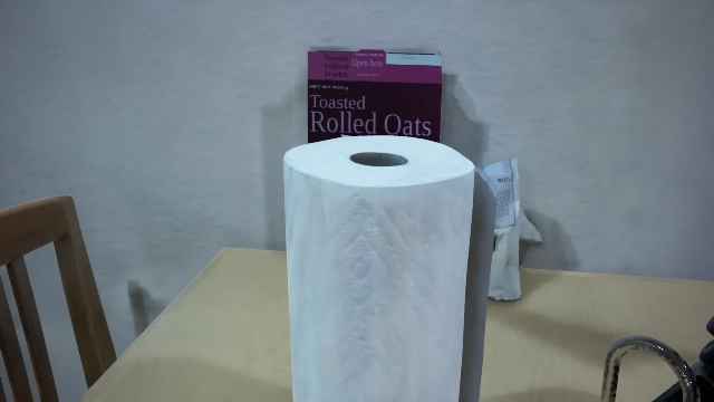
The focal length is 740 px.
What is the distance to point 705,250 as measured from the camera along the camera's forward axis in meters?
1.099

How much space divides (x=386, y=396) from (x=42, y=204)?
0.688m

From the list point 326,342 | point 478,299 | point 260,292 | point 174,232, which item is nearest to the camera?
point 326,342

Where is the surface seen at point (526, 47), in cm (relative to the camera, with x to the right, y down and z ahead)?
(24.0, -21.7, 104.9)

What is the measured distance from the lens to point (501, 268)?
98.8 cm

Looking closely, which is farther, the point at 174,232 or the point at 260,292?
the point at 174,232

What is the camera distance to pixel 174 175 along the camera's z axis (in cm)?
116.4

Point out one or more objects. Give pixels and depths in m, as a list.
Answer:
- white paper towel roll [356,216]: 0.487 m
- metal holder [610,363]: 0.277 m
- chair [90,318]: 1.101 m

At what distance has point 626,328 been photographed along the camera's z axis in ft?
3.022

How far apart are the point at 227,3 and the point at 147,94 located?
7.38 inches

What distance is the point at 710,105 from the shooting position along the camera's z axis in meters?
1.042

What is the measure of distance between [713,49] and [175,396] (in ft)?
2.736

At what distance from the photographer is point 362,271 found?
1.634ft

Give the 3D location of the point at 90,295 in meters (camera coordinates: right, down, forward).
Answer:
(-0.397, 0.141, 1.104)

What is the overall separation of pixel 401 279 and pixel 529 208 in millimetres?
652

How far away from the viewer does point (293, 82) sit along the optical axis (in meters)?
1.101

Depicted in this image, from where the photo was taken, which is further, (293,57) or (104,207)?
(104,207)

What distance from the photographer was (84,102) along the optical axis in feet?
3.766
